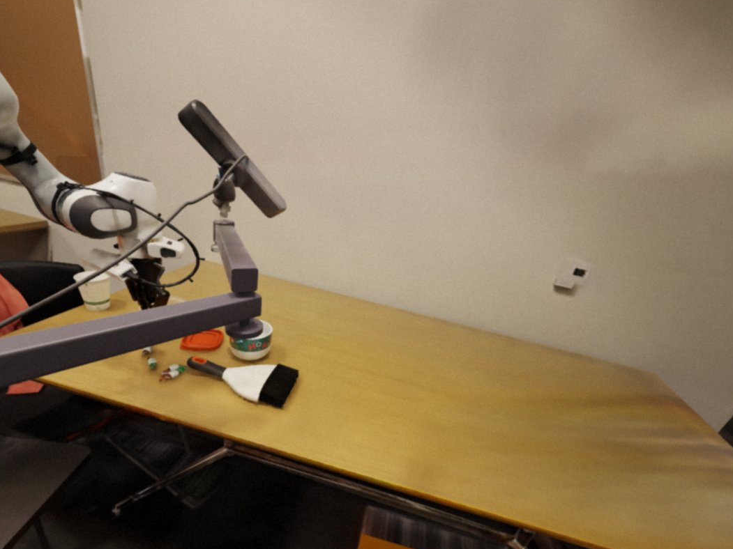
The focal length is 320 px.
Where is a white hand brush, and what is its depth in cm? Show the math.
Position in the image: (262, 384)
Edges: (186, 361), (291, 389)
Size in the image = sqrt((291 - 186)^2 + (389 - 361)^2) = 109 px
Real size ≈ 28.6 cm
Distance from the camera = focal length * real size / size in the image = 320 * 28.6 / 109 = 84.0 cm
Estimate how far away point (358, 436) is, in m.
0.789
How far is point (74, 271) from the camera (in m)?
1.179
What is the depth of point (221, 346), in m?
1.002
